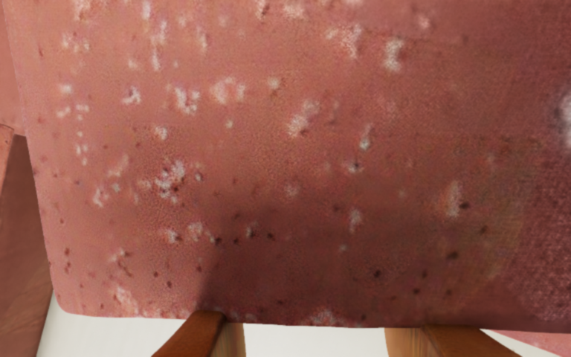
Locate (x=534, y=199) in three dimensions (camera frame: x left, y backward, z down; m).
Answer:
(-0.045, -0.083, 0.004)

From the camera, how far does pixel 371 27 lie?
0.279 ft

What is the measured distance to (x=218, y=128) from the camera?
9.6 centimetres

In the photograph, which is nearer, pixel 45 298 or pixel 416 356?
pixel 416 356

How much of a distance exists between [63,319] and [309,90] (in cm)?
20.8

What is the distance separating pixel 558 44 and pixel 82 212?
4.08 inches

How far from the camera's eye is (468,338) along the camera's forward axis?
0.09 metres

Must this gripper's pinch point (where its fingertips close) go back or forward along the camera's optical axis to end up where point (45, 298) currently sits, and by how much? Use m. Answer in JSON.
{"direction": "forward", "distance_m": 0.106}

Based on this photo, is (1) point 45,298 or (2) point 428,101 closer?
(2) point 428,101

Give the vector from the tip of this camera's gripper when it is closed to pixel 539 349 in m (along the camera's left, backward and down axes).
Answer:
(-0.101, -0.072, 0.038)

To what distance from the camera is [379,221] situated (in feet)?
0.30

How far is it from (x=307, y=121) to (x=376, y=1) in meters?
0.03

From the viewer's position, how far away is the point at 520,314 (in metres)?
0.09

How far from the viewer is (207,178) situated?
0.10 m

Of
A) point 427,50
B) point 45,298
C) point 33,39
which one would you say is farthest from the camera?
point 45,298

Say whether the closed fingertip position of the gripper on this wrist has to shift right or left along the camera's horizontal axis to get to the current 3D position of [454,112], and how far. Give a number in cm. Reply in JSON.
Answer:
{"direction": "right", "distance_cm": 2.3}

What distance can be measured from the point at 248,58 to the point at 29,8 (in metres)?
0.05

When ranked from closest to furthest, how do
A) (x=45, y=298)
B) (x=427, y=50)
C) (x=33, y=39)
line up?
(x=427, y=50), (x=33, y=39), (x=45, y=298)

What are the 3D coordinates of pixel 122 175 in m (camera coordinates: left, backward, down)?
(0.037, -0.104, -0.001)

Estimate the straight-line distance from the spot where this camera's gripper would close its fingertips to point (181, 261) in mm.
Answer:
41

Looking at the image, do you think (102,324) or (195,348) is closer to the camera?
(195,348)

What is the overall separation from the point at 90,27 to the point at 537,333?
0.16 m

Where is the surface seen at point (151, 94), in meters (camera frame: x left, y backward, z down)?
(0.029, -0.099, -0.018)

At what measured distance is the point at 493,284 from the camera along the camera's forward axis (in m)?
0.09

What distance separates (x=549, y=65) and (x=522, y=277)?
0.04 m

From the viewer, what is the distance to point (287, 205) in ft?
0.31

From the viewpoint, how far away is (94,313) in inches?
4.44
